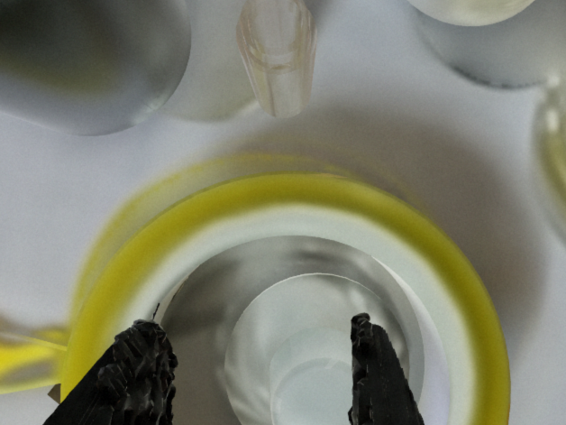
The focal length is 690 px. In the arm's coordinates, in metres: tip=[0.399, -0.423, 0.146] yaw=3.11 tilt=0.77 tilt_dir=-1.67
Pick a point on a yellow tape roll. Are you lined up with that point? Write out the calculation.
Yellow tape roll: pixel (232, 217)
Where the gripper would land if it went straight down: (278, 279)
Offset right in the picture ~ -0.011 m
Offset up in the picture ~ 0.019 m
Picture right, in the arm's axes = (cos(yaw), sin(yaw)) = (cos(3.11), sin(3.11)) = (-1.000, 0.032)
Picture up, in the arm's axes = (-sin(yaw), cos(yaw)) = (-0.032, -1.000)
Move = offset right * picture right + offset up * picture up = -0.011 * (-1.000, 0.032) + 0.019 * (-0.032, -1.000) = (0.010, -0.019) m
New position = tip + move = (0.399, -0.423) + (0.010, -0.019) = (0.409, -0.442) m
Length of the move = sqrt(0.010**2 + (-0.019)**2) = 0.021 m
Lined up (within 0.02 m)? 0.021 >= 0.02, so no
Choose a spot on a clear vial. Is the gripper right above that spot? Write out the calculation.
Clear vial: pixel (264, 34)
Where the gripper would land if it went straight down: (278, 279)
Offset right in the picture ~ -0.002 m
Offset up in the picture ~ 0.064 m
Picture right, in the arm's axes = (cos(yaw), sin(yaw)) = (cos(3.11), sin(3.11)) = (-1.000, 0.032)
Picture up, in the arm's axes = (-sin(yaw), cos(yaw)) = (-0.032, -1.000)
Move = offset right * picture right + offset up * picture up = -0.002 * (-1.000, 0.032) + 0.064 * (-0.032, -1.000) = (0.000, -0.064) m
New position = tip + move = (0.399, -0.423) + (0.000, -0.064) = (0.399, -0.487) m
Length of the move = sqrt(0.000**2 + (-0.064)**2) = 0.064 m
Lined up (within 0.02 m)? 0.064 >= 0.02, so no
